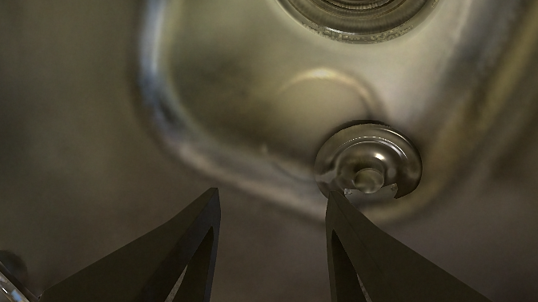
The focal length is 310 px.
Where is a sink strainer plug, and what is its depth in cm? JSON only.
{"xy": [359, 162], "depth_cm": 23.4}
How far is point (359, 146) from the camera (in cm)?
23.1
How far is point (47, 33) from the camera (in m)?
0.128
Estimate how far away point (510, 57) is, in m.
0.160
